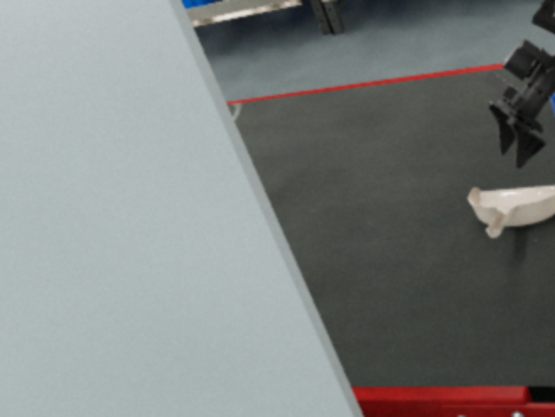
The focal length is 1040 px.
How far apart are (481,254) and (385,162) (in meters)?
0.546

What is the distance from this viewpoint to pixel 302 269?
8.098 ft

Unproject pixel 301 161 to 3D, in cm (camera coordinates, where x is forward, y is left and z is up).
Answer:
(291.0, -6.7, 13.3)

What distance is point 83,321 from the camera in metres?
2.055

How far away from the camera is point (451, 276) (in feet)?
7.349

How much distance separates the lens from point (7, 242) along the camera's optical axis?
198.8 cm

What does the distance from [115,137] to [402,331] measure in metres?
0.770

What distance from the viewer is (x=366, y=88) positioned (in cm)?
314.0

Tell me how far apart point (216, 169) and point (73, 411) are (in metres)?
0.826

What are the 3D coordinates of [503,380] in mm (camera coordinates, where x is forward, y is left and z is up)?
(1926, -422, -322)

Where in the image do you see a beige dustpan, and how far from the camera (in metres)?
(515, 210), 2.256 metres

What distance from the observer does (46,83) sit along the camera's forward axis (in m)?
1.704

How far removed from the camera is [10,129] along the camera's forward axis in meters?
1.798

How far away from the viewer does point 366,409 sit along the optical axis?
2042 mm

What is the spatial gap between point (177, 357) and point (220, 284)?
0.797 feet
